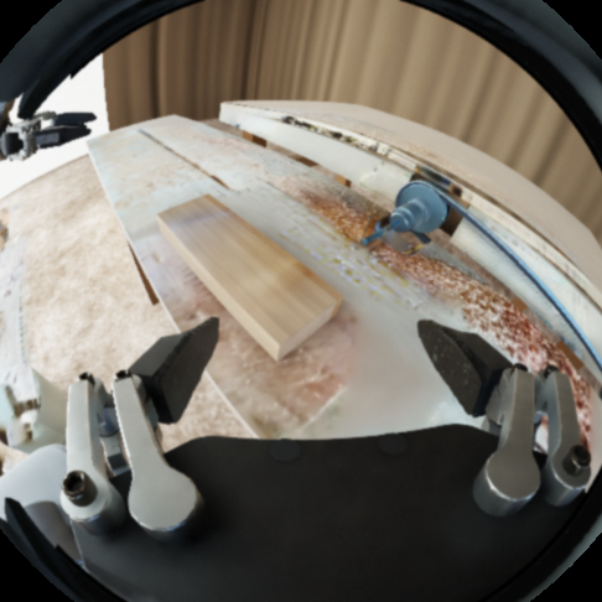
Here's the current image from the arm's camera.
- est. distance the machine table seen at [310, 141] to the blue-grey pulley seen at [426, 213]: 14 inches.
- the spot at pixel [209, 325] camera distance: 4 inches.
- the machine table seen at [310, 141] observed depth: 22 inches.
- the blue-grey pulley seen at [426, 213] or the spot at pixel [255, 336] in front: The spot at pixel [255, 336].
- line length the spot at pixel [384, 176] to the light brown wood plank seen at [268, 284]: 16 inches.
